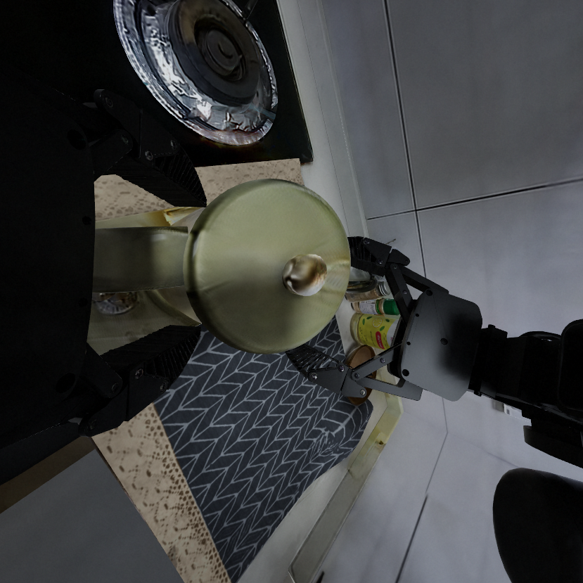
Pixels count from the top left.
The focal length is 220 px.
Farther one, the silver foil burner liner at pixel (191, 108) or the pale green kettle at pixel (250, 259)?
the silver foil burner liner

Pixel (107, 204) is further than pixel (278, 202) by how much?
10.2 cm

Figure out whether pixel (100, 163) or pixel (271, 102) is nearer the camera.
pixel (100, 163)

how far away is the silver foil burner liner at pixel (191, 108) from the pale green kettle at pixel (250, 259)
29.3 cm

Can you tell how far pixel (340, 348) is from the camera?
54.2 cm

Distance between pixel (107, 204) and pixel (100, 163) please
22.0 cm

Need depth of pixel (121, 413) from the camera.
10.8 cm

